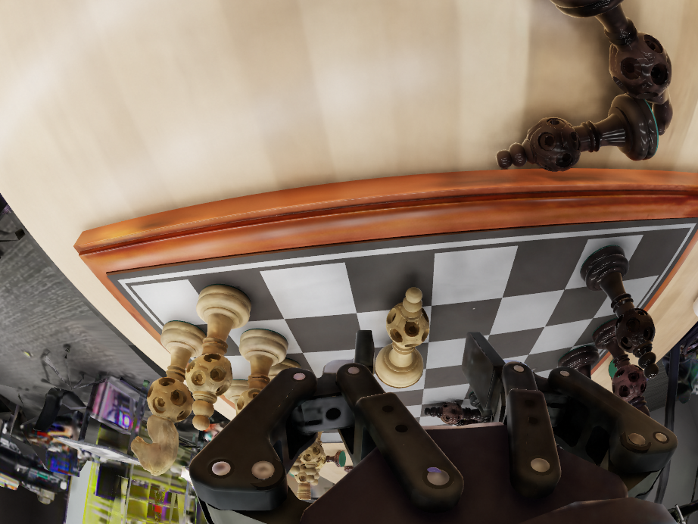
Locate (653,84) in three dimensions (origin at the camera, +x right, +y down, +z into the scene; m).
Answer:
(0.105, -0.063, 0.076)

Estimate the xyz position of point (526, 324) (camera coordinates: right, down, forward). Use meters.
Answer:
(0.110, 0.038, 0.195)

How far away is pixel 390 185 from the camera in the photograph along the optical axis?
138 millimetres

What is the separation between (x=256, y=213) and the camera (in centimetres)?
14.0

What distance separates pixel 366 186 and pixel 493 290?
8.6 centimetres

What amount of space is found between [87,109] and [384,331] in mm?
190

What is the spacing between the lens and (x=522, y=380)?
106mm

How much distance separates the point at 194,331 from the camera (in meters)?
0.189

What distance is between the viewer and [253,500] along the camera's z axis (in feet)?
0.204

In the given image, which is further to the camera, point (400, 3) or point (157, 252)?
point (157, 252)

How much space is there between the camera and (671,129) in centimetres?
11.0

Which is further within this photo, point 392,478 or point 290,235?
point 290,235

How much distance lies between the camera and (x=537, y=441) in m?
0.070

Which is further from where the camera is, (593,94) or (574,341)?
(574,341)

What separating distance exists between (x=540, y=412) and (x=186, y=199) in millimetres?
164

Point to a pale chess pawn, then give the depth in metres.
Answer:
(213, 304), 0.157 metres

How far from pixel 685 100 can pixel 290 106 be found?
0.185 meters

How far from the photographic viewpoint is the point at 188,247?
147 millimetres
